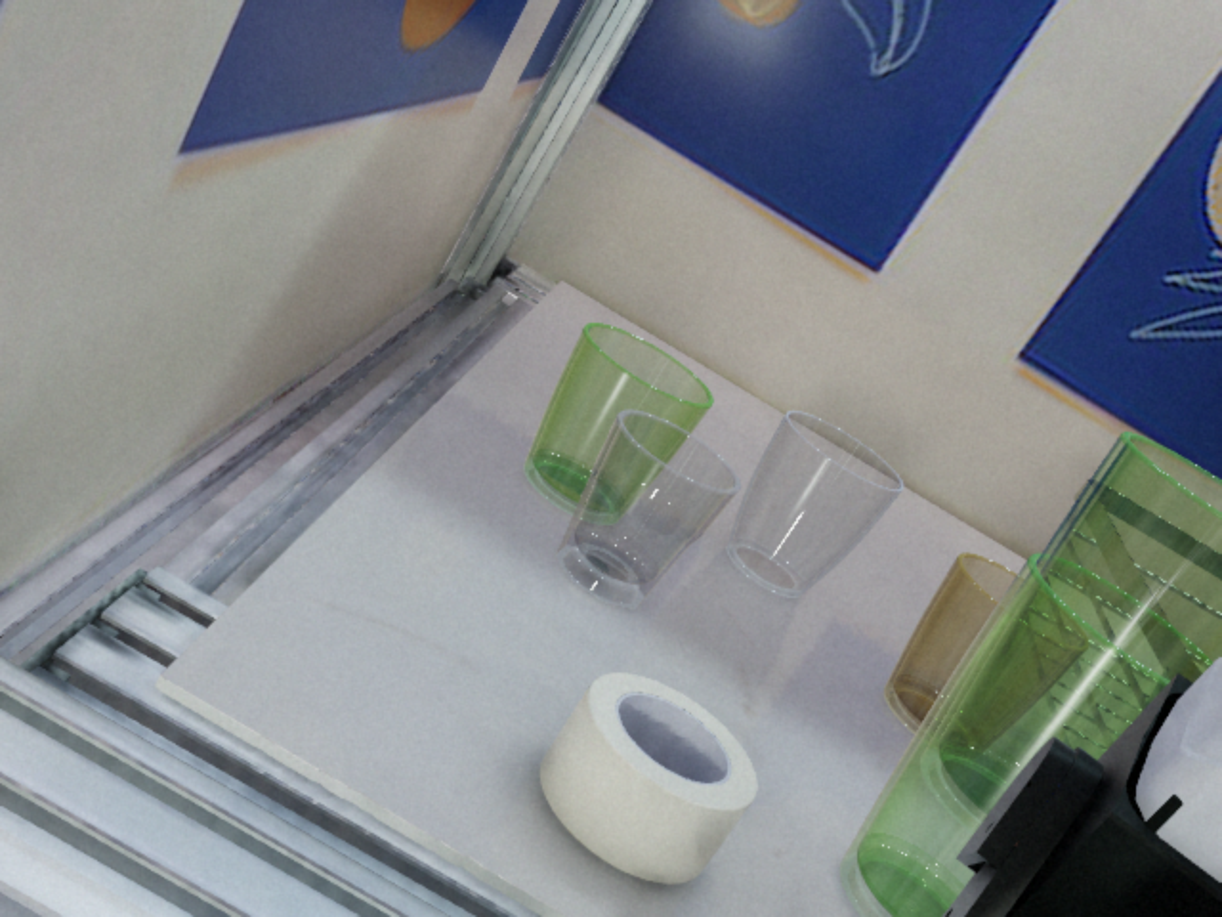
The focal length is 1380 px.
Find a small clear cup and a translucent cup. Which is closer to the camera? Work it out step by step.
Small clear cup: pixel (640, 490), depth: about 59.3 cm
Translucent cup: pixel (787, 533), depth: about 71.9 cm
Comparison: 59.3 < 71.9
Closer to the camera: small clear cup
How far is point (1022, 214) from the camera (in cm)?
103.1
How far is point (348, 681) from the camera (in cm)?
46.2
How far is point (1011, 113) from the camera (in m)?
1.01
